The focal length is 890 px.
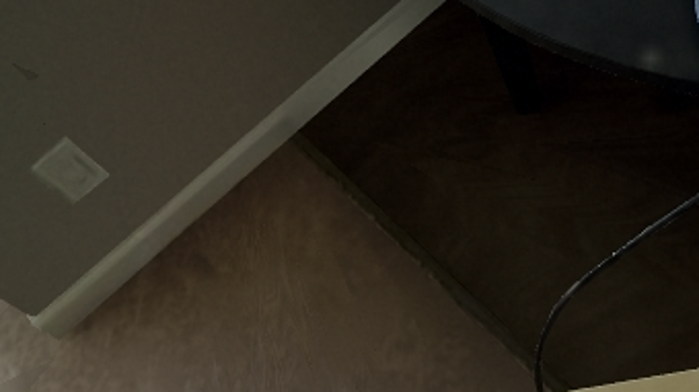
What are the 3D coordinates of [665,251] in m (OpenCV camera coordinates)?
(0.501, 0.089, 1.381)

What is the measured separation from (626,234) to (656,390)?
869mm

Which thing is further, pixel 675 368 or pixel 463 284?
pixel 463 284

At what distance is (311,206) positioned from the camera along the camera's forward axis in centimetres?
166.7

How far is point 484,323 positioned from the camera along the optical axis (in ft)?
4.690

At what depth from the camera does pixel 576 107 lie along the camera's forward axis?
1.565m

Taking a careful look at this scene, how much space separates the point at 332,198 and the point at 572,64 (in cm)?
51.3

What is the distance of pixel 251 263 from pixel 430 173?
0.367 metres

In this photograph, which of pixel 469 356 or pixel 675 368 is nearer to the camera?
pixel 675 368

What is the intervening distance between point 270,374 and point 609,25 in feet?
3.235

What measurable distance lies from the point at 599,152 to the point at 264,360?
67.7 cm

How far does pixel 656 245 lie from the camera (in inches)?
54.74

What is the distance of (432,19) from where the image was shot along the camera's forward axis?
1787mm

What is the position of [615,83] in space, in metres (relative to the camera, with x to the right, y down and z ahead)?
(0.482, -0.204, 1.561)

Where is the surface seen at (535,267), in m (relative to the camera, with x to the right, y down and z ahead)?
(0.306, 0.118, 1.447)

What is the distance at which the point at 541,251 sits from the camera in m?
1.457

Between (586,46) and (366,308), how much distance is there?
2.891ft

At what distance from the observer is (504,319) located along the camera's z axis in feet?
4.674

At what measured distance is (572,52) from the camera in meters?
0.725

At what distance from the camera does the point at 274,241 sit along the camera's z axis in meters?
1.658
